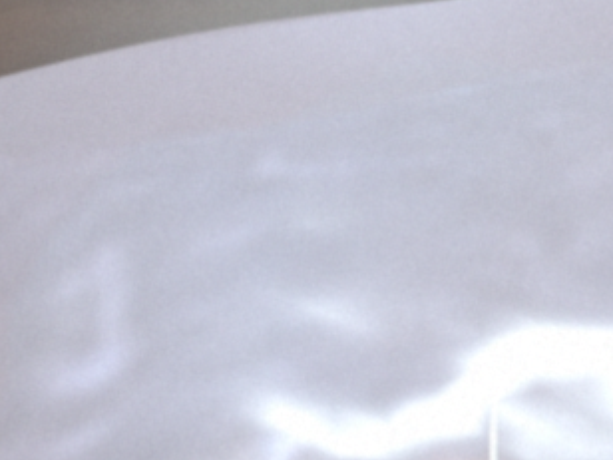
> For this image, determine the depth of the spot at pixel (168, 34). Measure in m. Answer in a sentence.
The camera sees the spot at pixel (168, 34) at a depth of 0.175 metres.
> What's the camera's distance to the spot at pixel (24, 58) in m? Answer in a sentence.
In this image, the depth of the spot at pixel (24, 58) is roughly 0.177 metres.
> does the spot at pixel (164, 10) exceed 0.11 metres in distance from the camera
Yes.
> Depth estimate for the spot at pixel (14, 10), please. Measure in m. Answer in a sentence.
In camera coordinates, the spot at pixel (14, 10) has a depth of 0.179 metres.
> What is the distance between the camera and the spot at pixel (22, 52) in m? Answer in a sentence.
Measured from the camera, the spot at pixel (22, 52) is 0.177 metres away.
